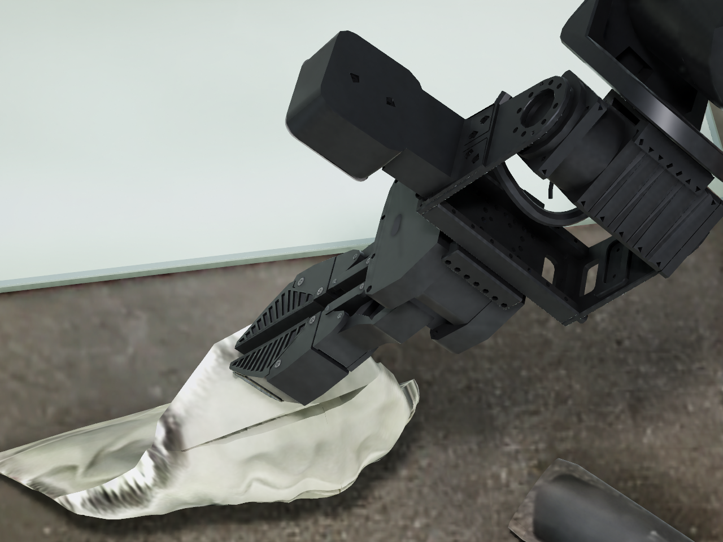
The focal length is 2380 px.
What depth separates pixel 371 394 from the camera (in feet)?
4.104

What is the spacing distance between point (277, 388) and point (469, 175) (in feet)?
0.660

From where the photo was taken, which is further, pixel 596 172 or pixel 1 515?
pixel 1 515

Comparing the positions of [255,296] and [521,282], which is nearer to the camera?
[521,282]

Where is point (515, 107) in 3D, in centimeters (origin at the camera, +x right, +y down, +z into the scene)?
(6.7, -7.1, 103.3)

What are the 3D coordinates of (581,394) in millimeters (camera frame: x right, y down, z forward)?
(131, 73, 1411)

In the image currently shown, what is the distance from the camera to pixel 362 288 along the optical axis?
3.729ft

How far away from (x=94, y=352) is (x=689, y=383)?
0.355 meters

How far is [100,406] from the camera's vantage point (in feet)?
4.552

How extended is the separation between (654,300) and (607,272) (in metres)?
0.370

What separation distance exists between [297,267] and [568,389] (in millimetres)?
180

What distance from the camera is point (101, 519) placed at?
1.351 meters

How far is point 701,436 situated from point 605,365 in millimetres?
71

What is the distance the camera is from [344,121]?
1.011 m

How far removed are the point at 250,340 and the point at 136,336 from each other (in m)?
0.215

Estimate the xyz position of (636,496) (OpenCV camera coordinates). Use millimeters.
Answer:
(160, 131, 1379)

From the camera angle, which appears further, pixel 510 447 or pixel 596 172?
pixel 510 447

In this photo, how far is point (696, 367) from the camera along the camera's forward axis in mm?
1425

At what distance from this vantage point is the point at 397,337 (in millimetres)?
1120

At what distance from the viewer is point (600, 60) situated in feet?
3.393

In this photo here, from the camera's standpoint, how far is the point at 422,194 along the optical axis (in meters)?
1.046
